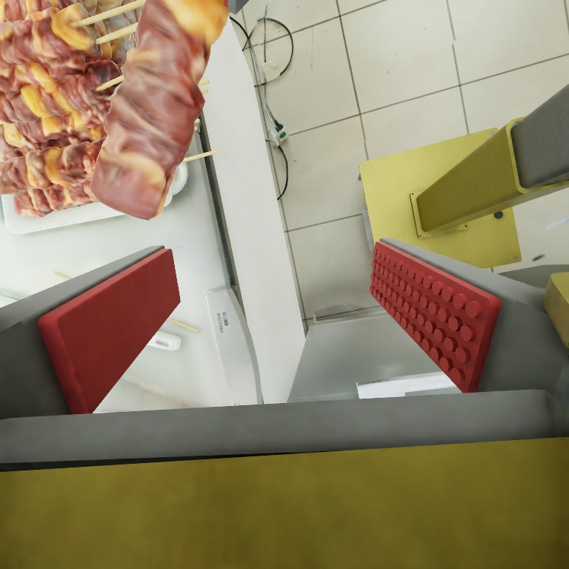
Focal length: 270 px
Q: How should I move, left or right, to get my gripper in line with the red meat skewer at pixel <47, 101>?
A: left
Q: What movement along the gripper's own three axes takes its tips to the point at <177, 9>, in cm? Positive means right and down and forward.
A: -5.4, -12.8, 9.7
Q: Compute the distance along the gripper's forward axis from the finger tips to the red meat skewer at pixel <47, 101>. [cm]
A: 29.8
Q: Hey, is the point at <87, 172> within 30cm of your fingertips right now? (yes/no)
A: No
Q: how much do we shift the wrist sideways to center the fingers on the point at <72, 102>
[cm] Count right as positive.
A: -24.8
